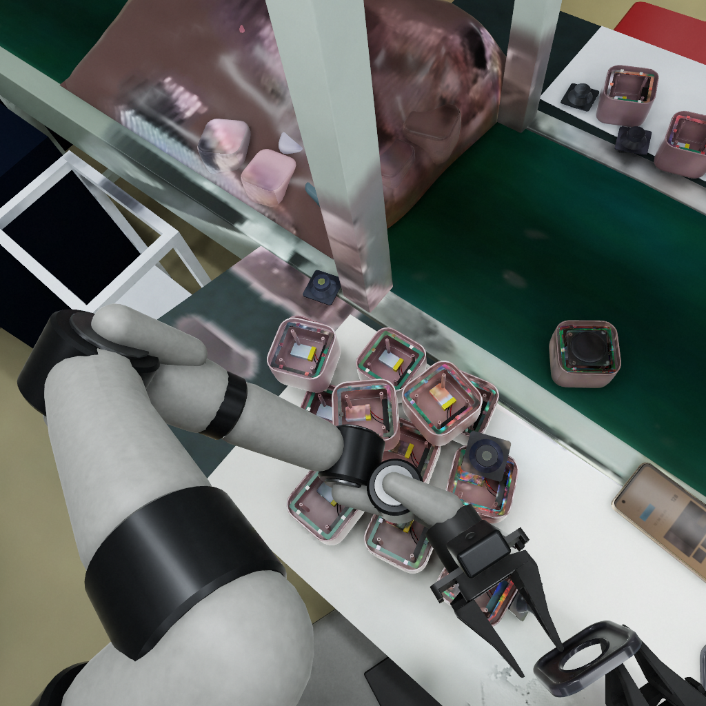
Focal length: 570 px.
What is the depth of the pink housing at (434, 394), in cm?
73.1
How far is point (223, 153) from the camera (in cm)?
99.1
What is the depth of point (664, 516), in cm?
72.8
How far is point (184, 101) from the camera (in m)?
1.076
